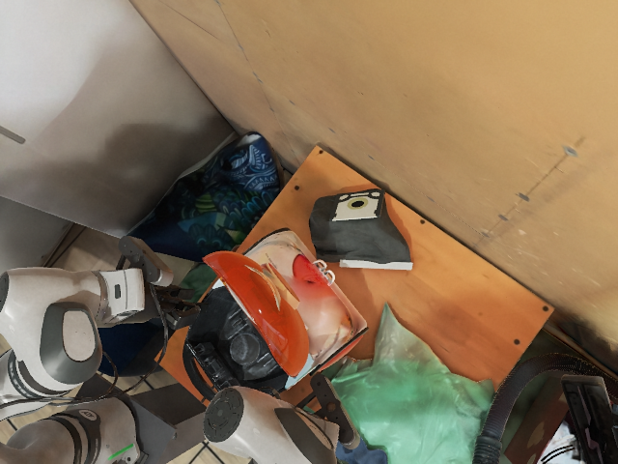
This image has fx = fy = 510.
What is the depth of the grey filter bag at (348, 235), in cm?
99.6
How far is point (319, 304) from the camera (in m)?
0.86
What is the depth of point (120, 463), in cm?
101.7
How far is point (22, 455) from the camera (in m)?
0.73
